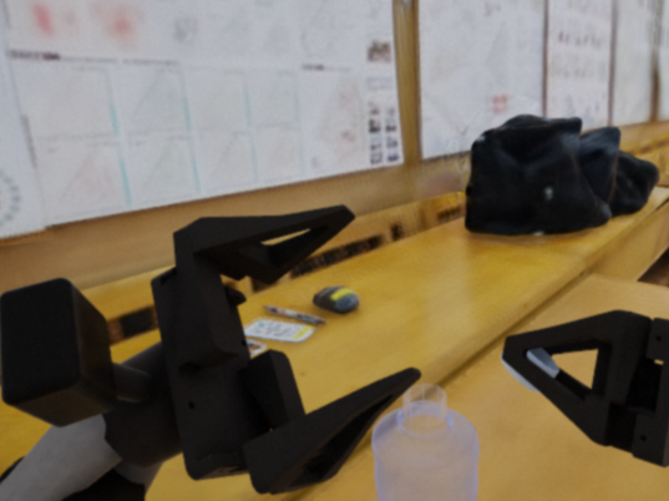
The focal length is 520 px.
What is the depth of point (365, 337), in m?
0.818
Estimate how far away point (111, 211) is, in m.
0.823
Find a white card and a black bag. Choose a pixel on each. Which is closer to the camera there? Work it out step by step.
White card: at (304, 328), depth ≈ 84.5 cm
Black bag: at (568, 172), depth ≈ 133.1 cm
Comparison: 84.5 < 133.1
Closer: white card
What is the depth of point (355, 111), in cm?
122.9
